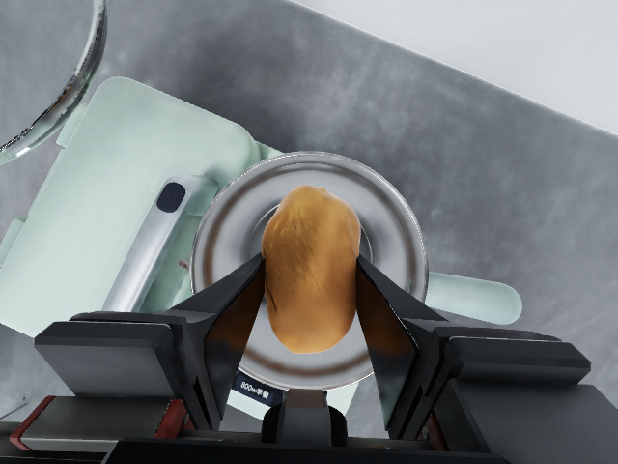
- estimated depth of the brown potato at pixel (318, 246): 11.0 centimeters
- deeper of the point at (477, 10) and the point at (551, 134): the point at (551, 134)
- which nearer the point at (283, 245) vs the point at (543, 215): the point at (283, 245)
